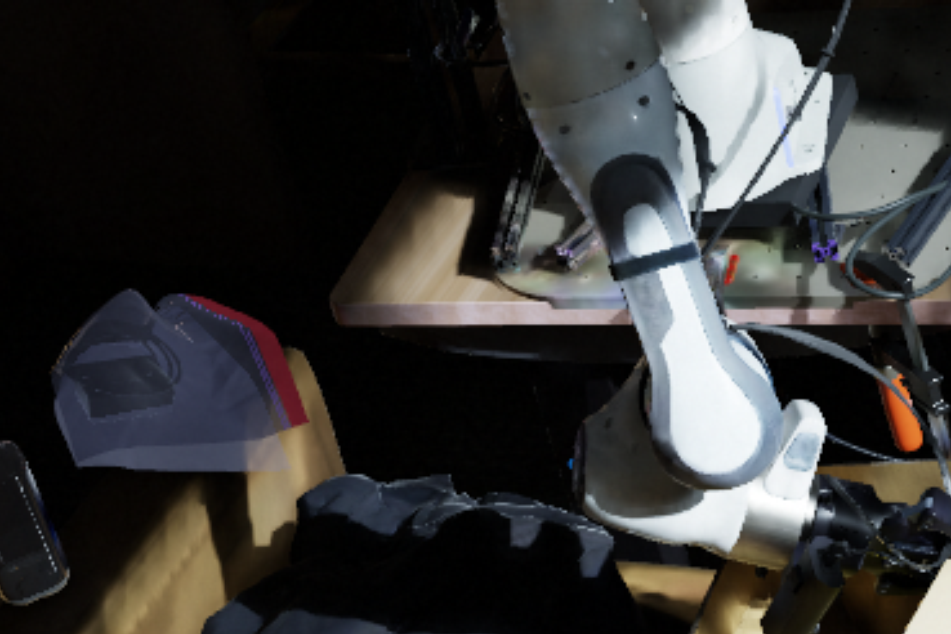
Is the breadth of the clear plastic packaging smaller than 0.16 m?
No
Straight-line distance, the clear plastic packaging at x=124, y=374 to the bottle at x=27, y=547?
Approximately 0.21 m
